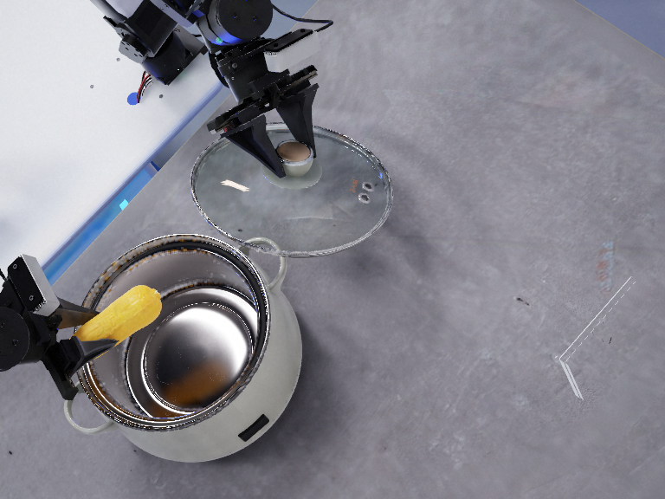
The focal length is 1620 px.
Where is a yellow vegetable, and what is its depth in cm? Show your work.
Location: (125, 313)
Endpoints: (109, 304), (131, 335)
Span in the image = sqrt((131 - 109)**2 + (335 - 304)**2) = 38 px
True span ~ 4.1 cm
Depth = focal length * true span / span in the image = 1620 * 4.1 / 38 = 174.8 cm
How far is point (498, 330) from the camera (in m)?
1.859
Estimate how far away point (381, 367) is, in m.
1.881
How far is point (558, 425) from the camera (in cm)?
179.3
